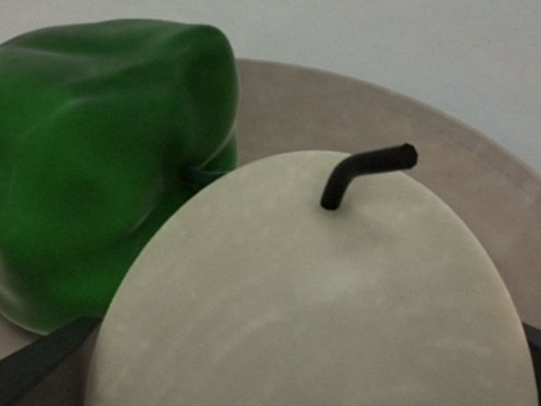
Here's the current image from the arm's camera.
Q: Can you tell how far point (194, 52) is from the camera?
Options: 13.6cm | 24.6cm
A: 13.6cm
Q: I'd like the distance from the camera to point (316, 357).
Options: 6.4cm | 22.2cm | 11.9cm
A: 6.4cm
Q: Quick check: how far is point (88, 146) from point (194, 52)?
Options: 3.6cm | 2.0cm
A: 3.6cm
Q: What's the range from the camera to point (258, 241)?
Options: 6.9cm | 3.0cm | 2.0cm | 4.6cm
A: 6.9cm
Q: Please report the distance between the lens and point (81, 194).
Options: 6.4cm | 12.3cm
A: 12.3cm
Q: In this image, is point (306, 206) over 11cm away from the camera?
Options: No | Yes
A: No
